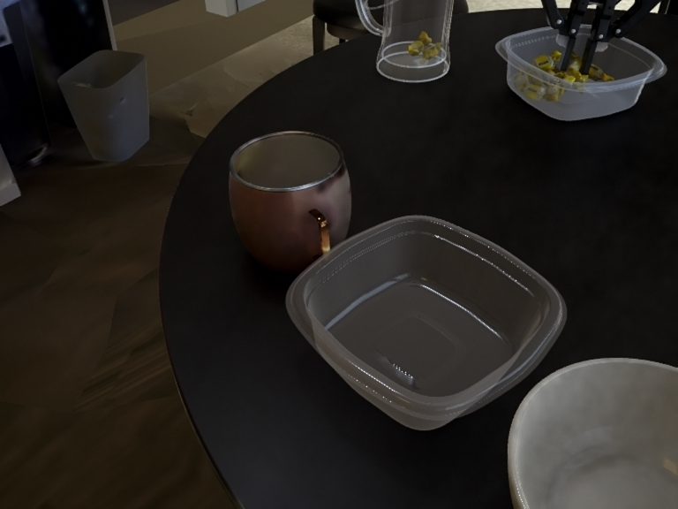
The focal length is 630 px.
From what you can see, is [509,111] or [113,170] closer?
[509,111]

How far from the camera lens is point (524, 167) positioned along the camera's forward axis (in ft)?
2.216

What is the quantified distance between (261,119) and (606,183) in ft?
1.306

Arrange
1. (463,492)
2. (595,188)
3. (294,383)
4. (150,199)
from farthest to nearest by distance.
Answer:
(150,199) > (595,188) > (294,383) > (463,492)

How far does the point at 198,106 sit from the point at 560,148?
187.9 centimetres

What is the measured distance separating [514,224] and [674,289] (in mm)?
149

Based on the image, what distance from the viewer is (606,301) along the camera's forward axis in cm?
52.2

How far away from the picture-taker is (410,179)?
25.97 inches

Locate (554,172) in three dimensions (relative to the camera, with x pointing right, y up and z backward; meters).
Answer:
(0.230, 0.087, -0.667)

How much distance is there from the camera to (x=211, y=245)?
582 millimetres

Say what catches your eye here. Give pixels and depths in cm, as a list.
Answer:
- copper mug (297,167): 56.8 cm
- clear glass mug (420,43): 79.7 cm
- empty clear lunch box (413,293): 53.0 cm

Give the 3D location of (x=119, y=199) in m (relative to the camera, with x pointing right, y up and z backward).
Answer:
(-0.670, 0.168, -1.909)

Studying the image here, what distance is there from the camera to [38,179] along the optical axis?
6.543 ft

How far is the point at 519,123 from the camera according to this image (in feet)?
2.451

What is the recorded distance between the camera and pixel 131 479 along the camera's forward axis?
120.7cm

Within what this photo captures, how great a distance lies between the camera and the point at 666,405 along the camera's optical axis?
1.266 feet

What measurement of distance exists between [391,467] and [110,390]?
1.107 meters

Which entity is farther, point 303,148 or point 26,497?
point 26,497
